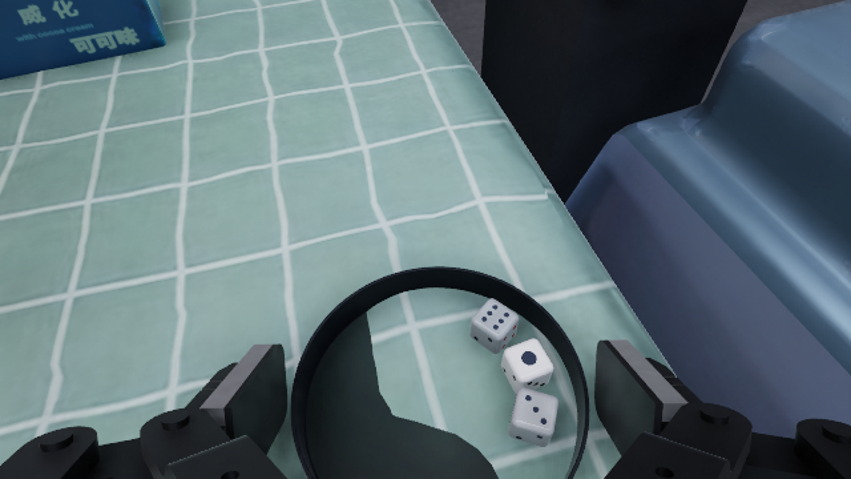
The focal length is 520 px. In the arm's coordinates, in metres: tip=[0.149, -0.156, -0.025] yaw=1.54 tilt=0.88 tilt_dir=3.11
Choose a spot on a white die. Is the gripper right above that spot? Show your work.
White die: pixel (486, 329)
Where the gripper would land: (439, 383)
Error right in the image ≈ 0.014 m
Error up in the image ≈ 0.012 m
Image right, in the arm's axes = (cos(yaw), sin(yaw)) = (cos(1.54), sin(1.54)) = (0.031, 1.000)
Image up, in the arm's axes = (-sin(yaw), cos(yaw)) = (-1.000, 0.031)
Move = error right * image right + error up * image up = 0.014 * (0.031, 1.000) + 0.012 * (-1.000, 0.031) = (-0.012, 0.014) m
New position = tip + move = (0.149, -0.156) + (-0.012, 0.014) = (0.137, -0.142) m
Distance to move = sqrt((-0.012)^2 + 0.014^2) = 0.018 m
Lined up (within 0.02 m)? 0.018 < 0.02, so yes
